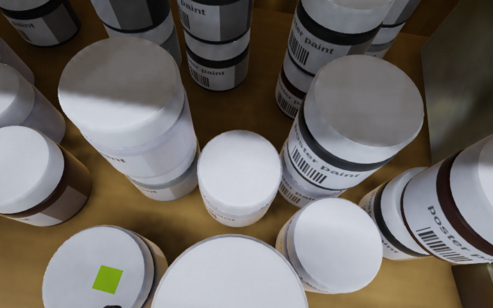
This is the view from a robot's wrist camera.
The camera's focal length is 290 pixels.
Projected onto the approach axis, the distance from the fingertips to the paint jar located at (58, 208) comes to 8.1 centimeters.
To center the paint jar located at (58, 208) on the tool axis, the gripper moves 10.5 centimeters to the left and 1.3 centimeters down.
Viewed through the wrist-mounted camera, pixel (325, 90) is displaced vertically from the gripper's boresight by 6.2 centimeters up.
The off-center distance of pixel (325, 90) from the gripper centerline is 3.6 centimeters to the right.
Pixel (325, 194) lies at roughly 17.1 centimeters from the camera.
